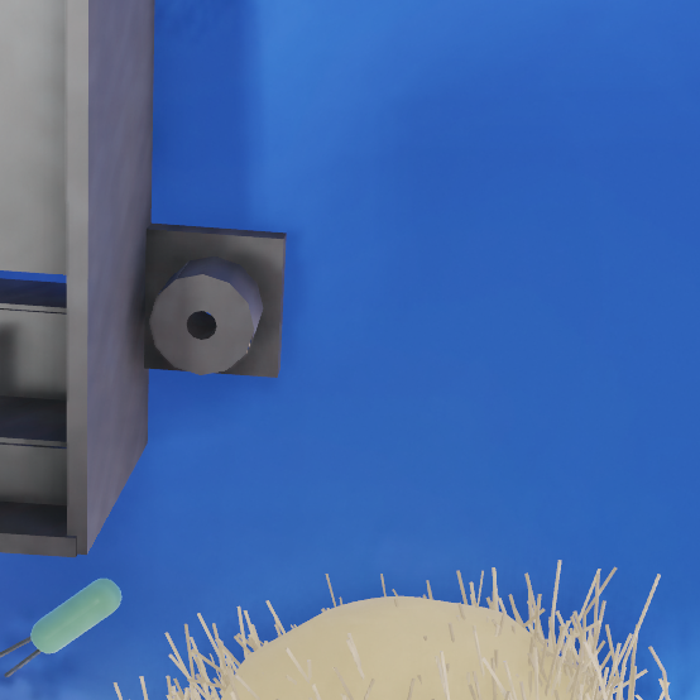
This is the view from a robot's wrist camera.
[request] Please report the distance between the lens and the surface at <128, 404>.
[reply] 14.3 centimetres
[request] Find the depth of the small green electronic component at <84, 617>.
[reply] 15.8 centimetres
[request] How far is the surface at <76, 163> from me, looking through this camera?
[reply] 11.8 centimetres
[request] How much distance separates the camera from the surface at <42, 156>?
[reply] 13.7 centimetres
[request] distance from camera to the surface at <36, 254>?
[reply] 13.9 centimetres
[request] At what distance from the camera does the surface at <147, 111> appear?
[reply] 14.2 centimetres
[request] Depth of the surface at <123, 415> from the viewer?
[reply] 14.1 centimetres
